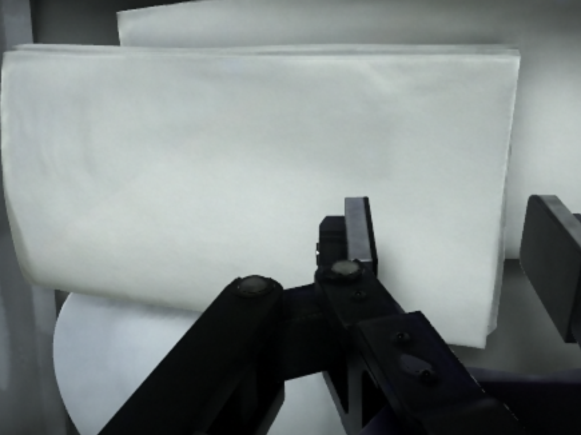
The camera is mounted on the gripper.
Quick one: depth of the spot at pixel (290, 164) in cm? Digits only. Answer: 20.6
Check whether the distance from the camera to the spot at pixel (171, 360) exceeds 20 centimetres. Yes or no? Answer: No
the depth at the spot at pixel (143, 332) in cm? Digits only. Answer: 33.9
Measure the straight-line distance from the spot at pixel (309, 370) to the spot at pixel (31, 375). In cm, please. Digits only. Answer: 29.9
